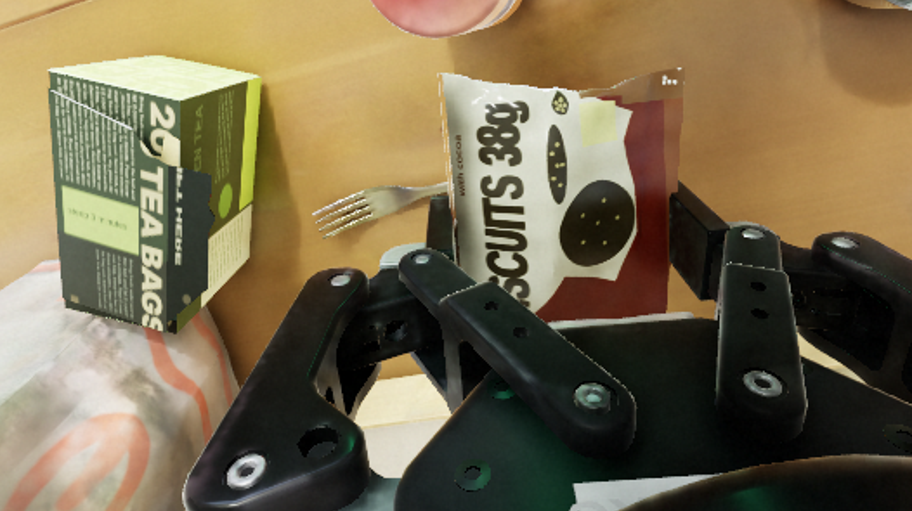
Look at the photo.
- Need to know how long the tea box is before moving on.
- It's 0.154 m long.
- distance from camera to the tea box?
- 0.257 m or so.
